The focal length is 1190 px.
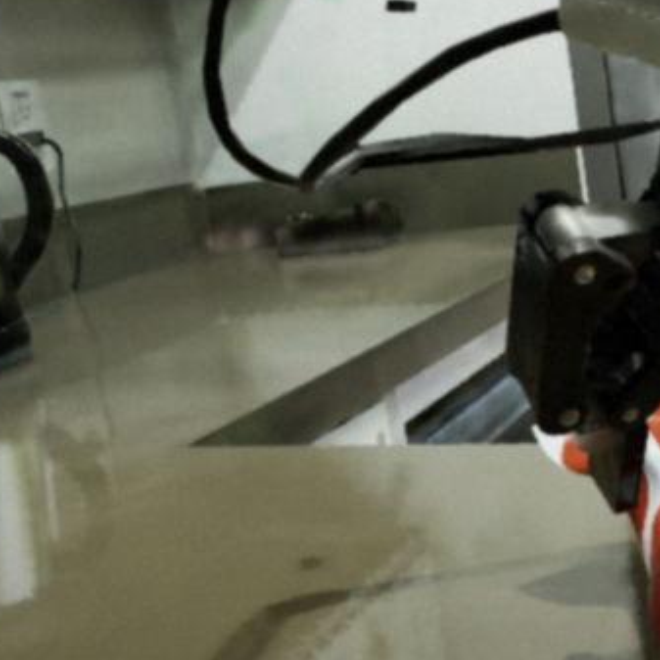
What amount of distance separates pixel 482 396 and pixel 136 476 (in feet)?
1.84

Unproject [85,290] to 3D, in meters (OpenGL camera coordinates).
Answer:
(-0.309, 0.051, -1.545)

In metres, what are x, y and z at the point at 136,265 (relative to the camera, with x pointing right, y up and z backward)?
(-0.260, 0.089, -1.631)

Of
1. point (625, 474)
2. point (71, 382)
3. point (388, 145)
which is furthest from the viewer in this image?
point (71, 382)

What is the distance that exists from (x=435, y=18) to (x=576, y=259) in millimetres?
1315

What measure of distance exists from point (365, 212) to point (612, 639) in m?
1.12

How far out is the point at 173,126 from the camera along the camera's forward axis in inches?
68.50

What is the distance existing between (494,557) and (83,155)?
123.5cm

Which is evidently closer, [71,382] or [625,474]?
[625,474]

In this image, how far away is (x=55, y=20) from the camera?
1545 millimetres

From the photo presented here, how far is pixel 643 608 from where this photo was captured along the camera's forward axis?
38.2 cm

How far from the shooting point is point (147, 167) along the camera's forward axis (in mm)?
1687

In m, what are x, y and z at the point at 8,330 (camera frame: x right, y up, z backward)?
(-0.272, 0.001, -1.043)

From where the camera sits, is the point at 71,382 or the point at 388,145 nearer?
the point at 388,145

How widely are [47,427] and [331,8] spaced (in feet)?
3.16

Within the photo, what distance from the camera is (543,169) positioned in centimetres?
148.6

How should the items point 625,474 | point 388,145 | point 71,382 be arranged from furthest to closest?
point 71,382 → point 388,145 → point 625,474

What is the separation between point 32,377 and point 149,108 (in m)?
0.79

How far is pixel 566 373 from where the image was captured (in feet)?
0.95

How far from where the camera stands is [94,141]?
5.242 ft

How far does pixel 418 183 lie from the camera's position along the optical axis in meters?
1.58

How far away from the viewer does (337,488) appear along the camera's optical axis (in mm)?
562
